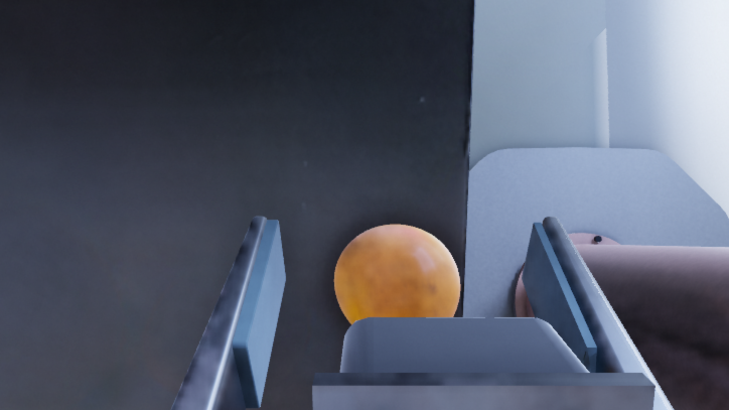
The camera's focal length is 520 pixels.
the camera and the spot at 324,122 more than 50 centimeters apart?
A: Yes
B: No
B: No
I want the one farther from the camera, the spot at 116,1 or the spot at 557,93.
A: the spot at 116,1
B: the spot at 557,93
B: the spot at 557,93
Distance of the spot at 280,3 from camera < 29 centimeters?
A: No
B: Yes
B: Yes
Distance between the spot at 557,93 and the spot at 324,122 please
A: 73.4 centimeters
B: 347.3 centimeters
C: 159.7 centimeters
A: 73.4 centimeters
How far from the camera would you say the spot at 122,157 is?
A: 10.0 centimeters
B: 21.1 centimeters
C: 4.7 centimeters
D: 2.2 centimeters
B: 21.1 centimeters
